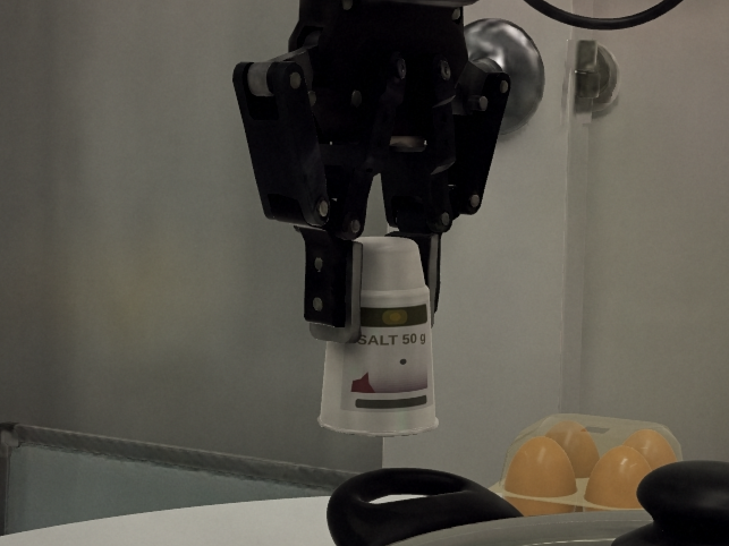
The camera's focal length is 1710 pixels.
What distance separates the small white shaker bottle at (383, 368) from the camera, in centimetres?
62

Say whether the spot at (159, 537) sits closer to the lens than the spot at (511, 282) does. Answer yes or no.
Yes

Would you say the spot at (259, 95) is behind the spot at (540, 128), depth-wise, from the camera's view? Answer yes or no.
No

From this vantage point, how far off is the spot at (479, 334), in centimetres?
138

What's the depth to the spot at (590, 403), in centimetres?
155

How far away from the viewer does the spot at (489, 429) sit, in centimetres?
139

